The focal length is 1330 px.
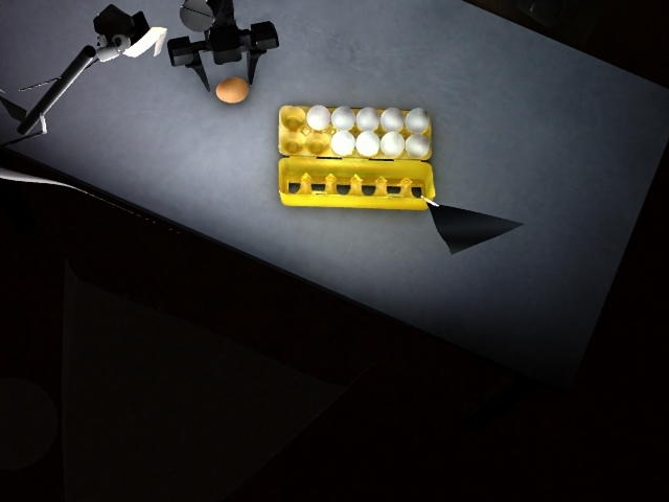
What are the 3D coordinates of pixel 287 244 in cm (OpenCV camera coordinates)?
(-8.0, -1.2, 228.6)

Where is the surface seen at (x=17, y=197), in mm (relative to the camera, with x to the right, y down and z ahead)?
(-664, -113, 2775)

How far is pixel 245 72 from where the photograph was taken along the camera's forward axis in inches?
92.98

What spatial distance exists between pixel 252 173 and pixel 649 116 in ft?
2.38

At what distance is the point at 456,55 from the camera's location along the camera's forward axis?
94.59 inches

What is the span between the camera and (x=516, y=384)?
2.42 metres

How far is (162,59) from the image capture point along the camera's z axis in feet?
7.73

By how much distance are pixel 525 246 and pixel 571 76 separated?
0.33 metres

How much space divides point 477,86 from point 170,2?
0.57 m

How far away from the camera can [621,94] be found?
7.902 feet

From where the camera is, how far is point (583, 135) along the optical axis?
2.38m

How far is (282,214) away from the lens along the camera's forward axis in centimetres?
229.9

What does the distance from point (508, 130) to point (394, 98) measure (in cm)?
21.1

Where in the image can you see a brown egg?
(238,91)

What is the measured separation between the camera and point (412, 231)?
2.31 meters
